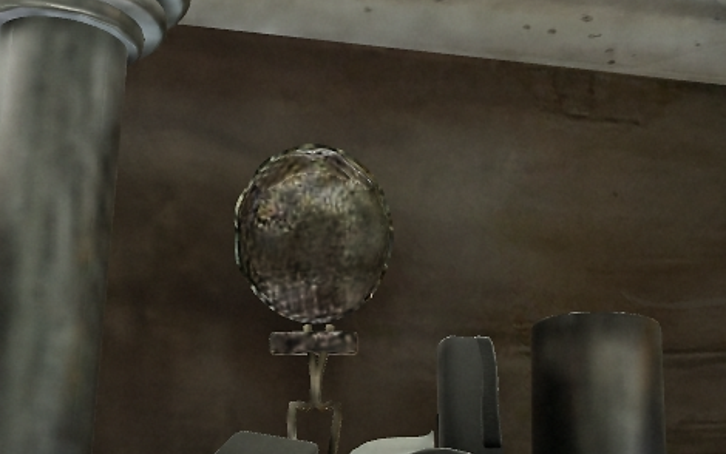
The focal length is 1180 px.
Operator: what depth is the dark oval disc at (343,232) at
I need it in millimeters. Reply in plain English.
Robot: Seen from the camera, the dark oval disc at (343,232) lies at a depth of 270 millimeters.
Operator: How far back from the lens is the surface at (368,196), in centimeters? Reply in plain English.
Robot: Looking through the camera, the surface at (368,196) is about 26.7 centimeters away.
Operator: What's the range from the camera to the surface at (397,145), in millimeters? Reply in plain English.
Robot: Looking through the camera, the surface at (397,145) is about 334 millimeters away.
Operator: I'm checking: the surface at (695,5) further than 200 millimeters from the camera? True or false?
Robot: true
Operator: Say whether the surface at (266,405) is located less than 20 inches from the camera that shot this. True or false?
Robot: true
